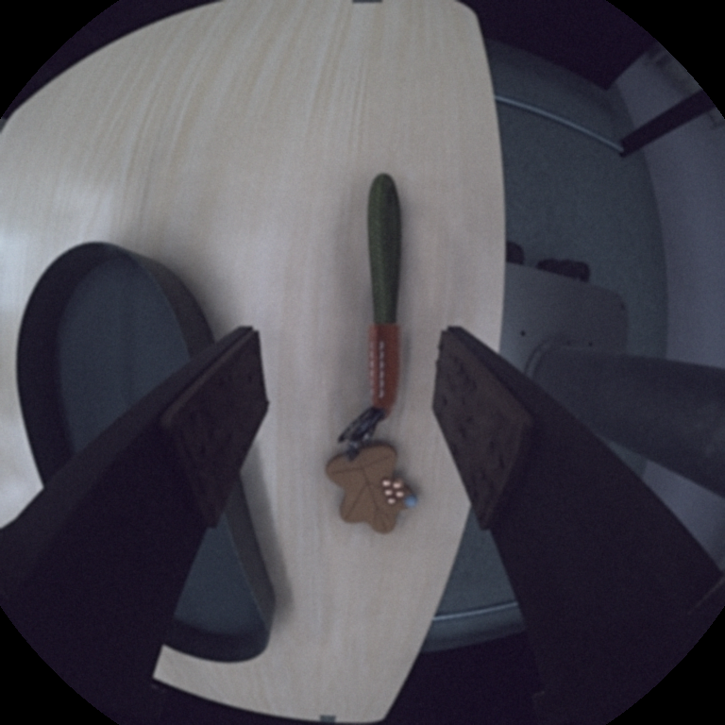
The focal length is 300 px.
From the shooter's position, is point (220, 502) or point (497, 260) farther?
point (497, 260)

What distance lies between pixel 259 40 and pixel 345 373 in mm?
238

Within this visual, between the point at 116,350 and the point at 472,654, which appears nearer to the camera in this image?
the point at 116,350

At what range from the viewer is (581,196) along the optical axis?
2.791ft

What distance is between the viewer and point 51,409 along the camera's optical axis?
5.02 inches

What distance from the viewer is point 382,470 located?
0.452 ft

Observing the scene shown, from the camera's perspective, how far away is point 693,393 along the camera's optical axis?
7.95 inches

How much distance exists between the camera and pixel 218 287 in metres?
0.133

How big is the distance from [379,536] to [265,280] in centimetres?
14.8

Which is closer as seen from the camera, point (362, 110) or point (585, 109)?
point (362, 110)

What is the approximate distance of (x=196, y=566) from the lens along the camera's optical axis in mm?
150

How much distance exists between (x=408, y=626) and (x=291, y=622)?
8.6cm

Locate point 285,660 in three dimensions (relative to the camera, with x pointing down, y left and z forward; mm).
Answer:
(262, 68, 166)

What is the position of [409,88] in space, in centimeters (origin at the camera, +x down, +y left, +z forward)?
(-15.9, -2.7, 12.1)

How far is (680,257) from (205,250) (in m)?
2.005

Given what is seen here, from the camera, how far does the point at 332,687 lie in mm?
174

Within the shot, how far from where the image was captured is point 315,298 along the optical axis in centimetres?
13.5
